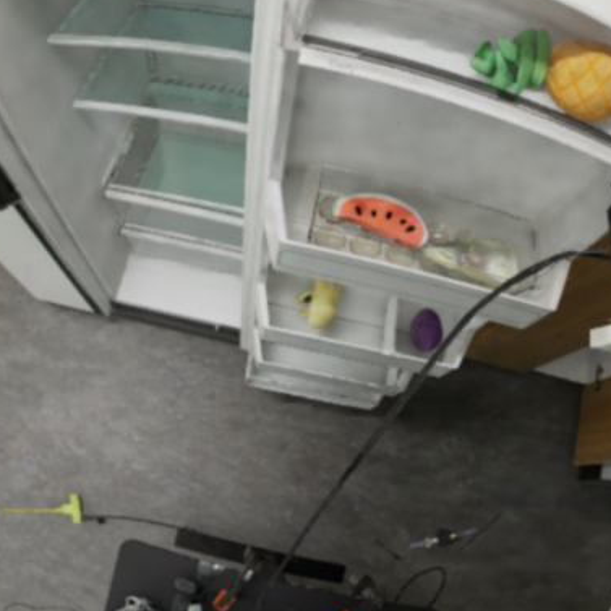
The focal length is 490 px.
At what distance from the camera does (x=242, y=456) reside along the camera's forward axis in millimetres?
1717

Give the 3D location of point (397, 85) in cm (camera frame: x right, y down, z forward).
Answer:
(8.0, -18.8, 38.4)

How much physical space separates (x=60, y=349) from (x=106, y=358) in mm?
199

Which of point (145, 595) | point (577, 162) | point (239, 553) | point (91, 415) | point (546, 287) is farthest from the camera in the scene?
point (91, 415)

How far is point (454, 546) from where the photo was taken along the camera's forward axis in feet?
5.573

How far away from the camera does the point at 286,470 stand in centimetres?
172.0

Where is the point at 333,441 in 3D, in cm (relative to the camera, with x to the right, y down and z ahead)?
(10.7, 50.7, 177.9)

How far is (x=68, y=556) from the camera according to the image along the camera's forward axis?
1.495 m

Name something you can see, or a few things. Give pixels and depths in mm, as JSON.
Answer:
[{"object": "plush watermelon slice", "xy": [376, 217], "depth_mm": 646}]

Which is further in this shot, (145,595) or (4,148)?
(4,148)

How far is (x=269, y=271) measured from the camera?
40.24 inches

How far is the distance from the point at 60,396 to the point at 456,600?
1.756 m

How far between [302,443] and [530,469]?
0.990 m

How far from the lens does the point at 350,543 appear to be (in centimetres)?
165.9

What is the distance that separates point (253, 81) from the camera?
564 mm

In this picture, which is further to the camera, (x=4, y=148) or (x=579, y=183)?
(x=4, y=148)

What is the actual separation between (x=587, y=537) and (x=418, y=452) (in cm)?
94.9

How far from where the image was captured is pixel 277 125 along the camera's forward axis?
51.6 centimetres
